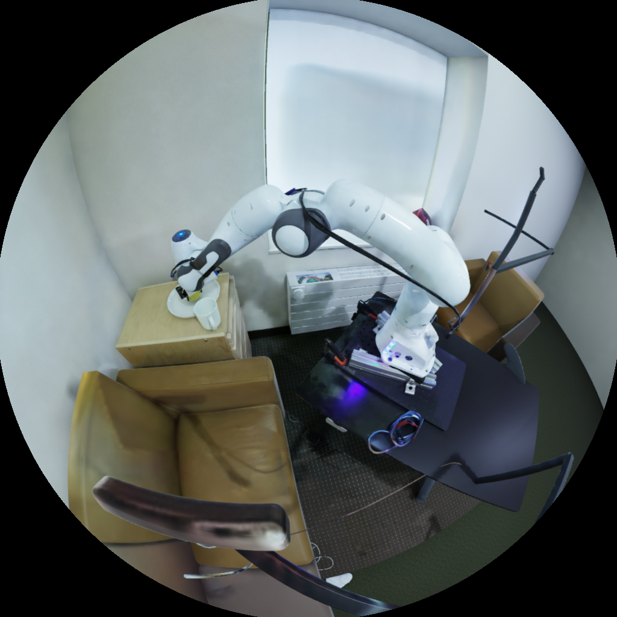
Q1. Is the cabinet top drawer at (235, 352) further back in the scene than the white cup at (211, 320)? Return a boolean.
A1. True

Q2. the depth at the spot at pixel (475, 431)? I need it in cm.
A2. 50.1 centimeters.

Q3. How far back from the lens is the spot at pixel (519, 363)? I need it in cm.
A3. 65.9 centimeters.

Q4. What's the straight distance from the white cup at (211, 320) over to the spot at pixel (484, 165)? I need it in cm.
A4. 181.2 centimeters.

Q5. what is distance of the spot at pixel (484, 165) to the camera
I need it in cm.
A5. 86.2 centimeters.

Q6. Which one is more in the foreground, the spot at pixel (282, 335) or the spot at pixel (184, 119)?
A6. The spot at pixel (184, 119).

